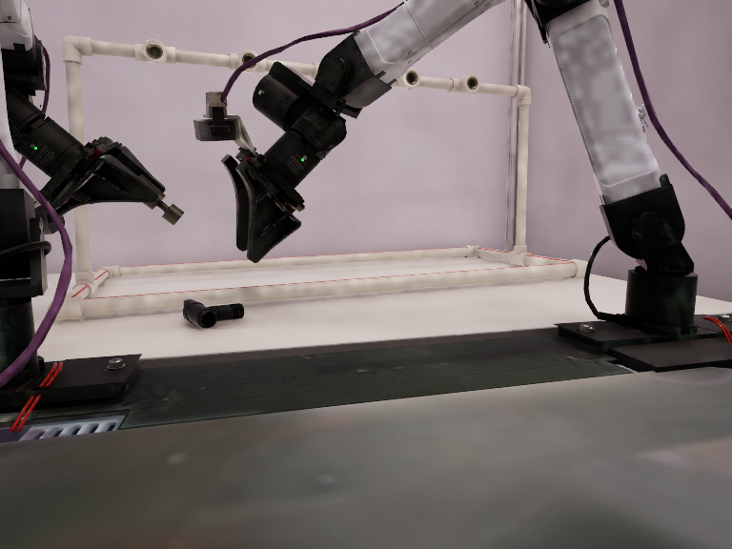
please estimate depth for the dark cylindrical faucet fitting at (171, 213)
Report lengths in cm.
About 64.5 cm.

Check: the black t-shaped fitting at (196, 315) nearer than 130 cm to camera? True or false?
True.

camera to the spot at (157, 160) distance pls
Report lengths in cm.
About 111.2 cm.

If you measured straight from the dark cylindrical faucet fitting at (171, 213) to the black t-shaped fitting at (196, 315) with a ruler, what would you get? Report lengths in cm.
About 16.1 cm.

